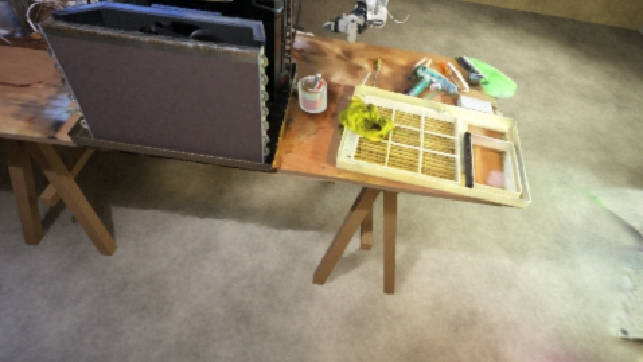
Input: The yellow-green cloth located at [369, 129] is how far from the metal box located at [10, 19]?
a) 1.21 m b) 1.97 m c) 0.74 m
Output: a)
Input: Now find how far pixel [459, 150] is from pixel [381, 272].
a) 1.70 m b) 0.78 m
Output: b)
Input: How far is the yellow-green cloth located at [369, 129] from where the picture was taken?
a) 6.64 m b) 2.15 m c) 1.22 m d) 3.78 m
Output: c)
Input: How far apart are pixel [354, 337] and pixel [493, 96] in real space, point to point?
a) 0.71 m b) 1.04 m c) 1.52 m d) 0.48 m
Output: b)
